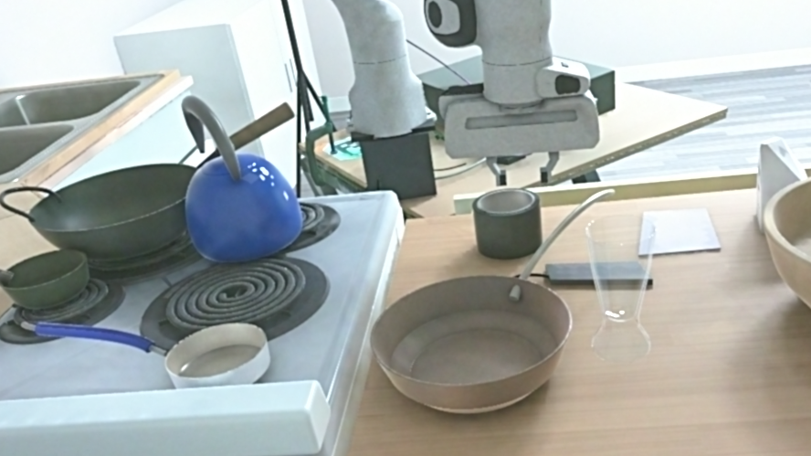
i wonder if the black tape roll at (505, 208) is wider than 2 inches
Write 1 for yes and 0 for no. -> 1
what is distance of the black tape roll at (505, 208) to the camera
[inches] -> around 42.2 inches
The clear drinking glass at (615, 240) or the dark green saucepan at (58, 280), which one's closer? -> the clear drinking glass
